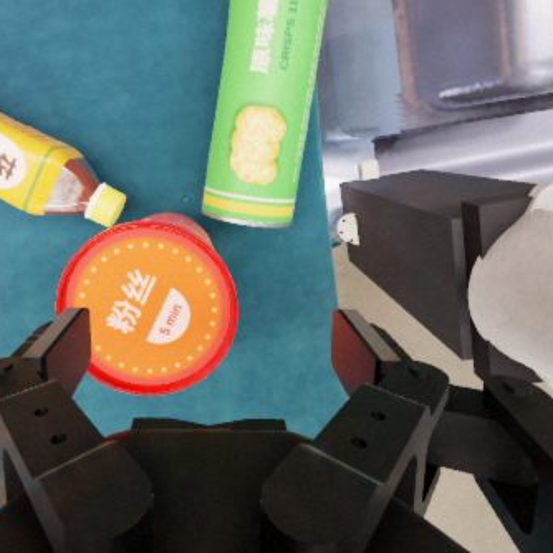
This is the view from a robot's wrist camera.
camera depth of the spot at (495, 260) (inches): 14.9
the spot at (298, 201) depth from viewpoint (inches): 14.5
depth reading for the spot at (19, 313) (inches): 14.2
